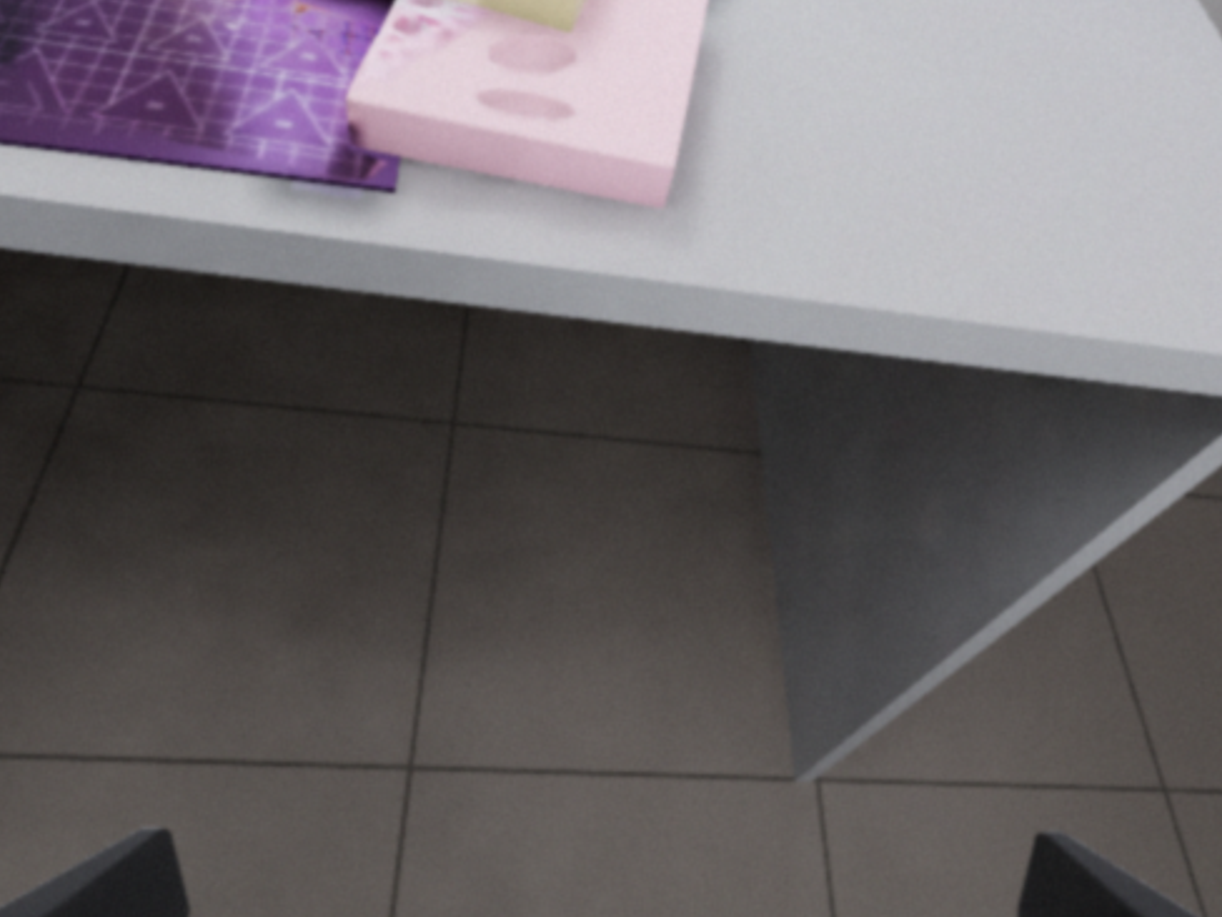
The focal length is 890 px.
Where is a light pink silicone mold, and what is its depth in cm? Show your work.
Location: (617, 108)
Endpoints: (375, 36), (688, 97)
Span in the image = sqrt((688 - 375)**2 + (97 - 36)**2) = 319 px
Actual span ~ 11.7 cm
Distance = focal length * actual span / span in the image = 890 * 11.7 / 319 = 32.6 cm
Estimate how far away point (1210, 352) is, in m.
0.35
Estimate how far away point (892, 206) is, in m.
0.36
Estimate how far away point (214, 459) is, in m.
1.07
